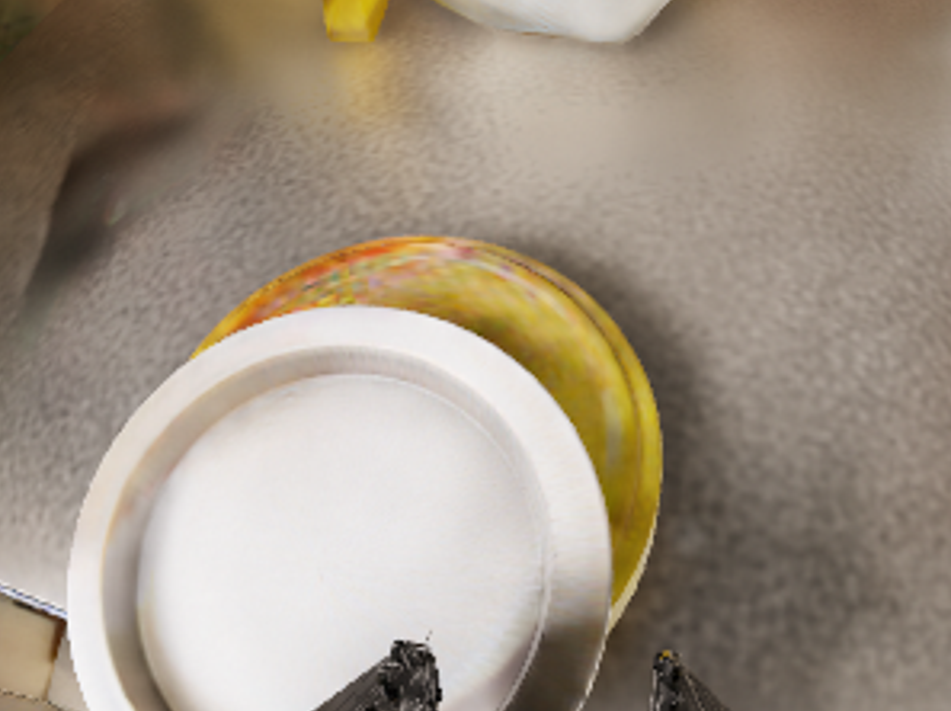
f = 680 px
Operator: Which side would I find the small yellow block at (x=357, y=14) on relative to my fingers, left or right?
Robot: Left
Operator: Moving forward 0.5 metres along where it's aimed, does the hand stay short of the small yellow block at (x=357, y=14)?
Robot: No
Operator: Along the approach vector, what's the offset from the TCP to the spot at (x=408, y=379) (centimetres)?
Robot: ~5.5 centimetres
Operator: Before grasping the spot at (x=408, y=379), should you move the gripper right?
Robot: No
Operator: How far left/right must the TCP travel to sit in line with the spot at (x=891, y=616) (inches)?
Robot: Right 2.9 inches
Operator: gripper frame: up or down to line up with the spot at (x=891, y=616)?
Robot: Down
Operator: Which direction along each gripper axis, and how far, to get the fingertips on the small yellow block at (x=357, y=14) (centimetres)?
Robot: Left 9.2 centimetres, then up 13.8 centimetres, then forward 21.0 centimetres
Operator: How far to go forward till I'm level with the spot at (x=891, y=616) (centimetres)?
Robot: ~3.9 centimetres
